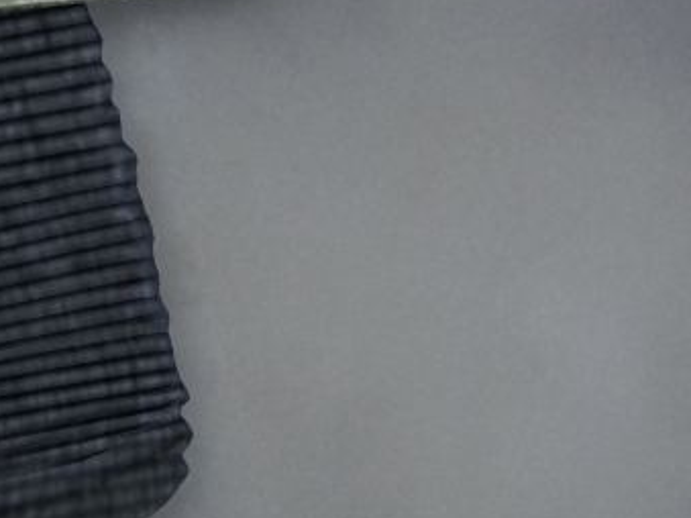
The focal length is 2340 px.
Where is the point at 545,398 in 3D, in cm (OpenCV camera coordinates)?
(2.8, 2.0, 33.2)

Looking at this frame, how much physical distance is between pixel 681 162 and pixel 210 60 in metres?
0.070

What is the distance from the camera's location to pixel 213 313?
33.0 centimetres

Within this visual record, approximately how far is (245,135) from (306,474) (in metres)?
0.049

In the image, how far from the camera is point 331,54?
336 mm

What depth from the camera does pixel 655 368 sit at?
33.4 cm

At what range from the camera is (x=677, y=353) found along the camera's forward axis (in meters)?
0.334

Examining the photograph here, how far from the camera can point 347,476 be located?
1.078 feet

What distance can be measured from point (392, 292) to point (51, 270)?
1.89 inches

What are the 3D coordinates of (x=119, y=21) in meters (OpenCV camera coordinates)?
(-0.032, -0.034, 0.334)

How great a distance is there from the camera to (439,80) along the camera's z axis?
0.337 metres

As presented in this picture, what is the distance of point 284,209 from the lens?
0.333m

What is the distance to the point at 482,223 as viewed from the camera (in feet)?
1.098

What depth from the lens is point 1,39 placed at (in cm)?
33.1

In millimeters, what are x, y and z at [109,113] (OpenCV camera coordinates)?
(-33, -21, 331)
